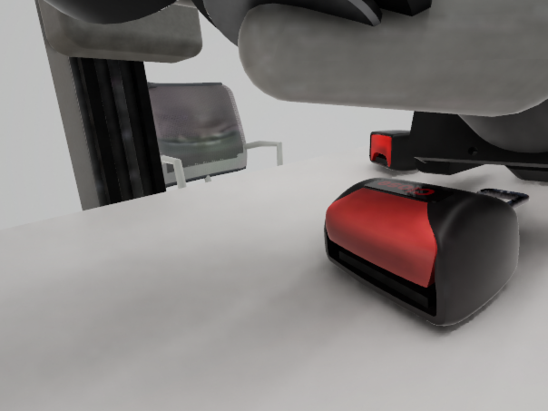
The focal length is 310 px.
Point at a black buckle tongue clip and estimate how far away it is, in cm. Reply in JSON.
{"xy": [406, 260], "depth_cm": 8.1}
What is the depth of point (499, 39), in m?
0.064
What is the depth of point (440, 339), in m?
0.077
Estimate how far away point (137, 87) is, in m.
0.486
